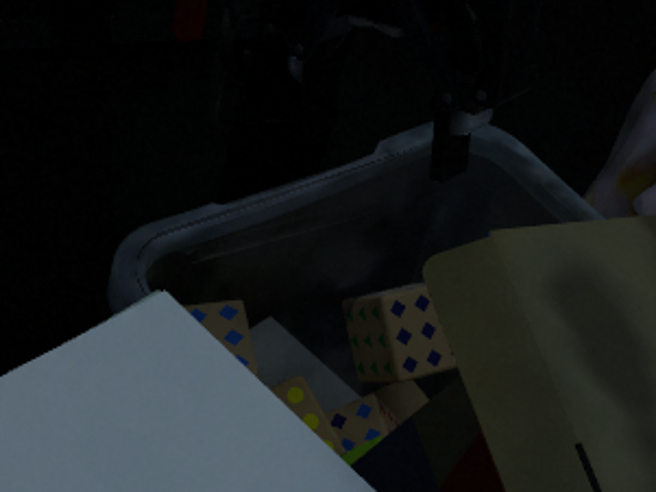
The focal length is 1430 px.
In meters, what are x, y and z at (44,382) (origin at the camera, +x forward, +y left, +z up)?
(0.518, 0.104, -0.050)

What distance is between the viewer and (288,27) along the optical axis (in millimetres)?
705

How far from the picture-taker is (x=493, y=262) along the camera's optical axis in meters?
0.511

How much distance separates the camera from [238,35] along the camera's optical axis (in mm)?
2228

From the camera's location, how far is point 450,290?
509 mm

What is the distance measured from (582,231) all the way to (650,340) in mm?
46

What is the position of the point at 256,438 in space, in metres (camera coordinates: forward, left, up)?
(0.527, 0.026, -0.071)

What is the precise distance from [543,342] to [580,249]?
0.047 meters

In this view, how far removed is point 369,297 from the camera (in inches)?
35.85

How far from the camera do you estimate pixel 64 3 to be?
2093 millimetres

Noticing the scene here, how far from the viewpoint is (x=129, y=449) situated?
19.92 inches

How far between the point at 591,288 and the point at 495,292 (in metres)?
0.038

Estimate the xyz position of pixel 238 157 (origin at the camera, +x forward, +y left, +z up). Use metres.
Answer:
(1.325, 0.083, 0.082)

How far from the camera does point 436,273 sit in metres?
0.511

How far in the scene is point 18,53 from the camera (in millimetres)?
2121
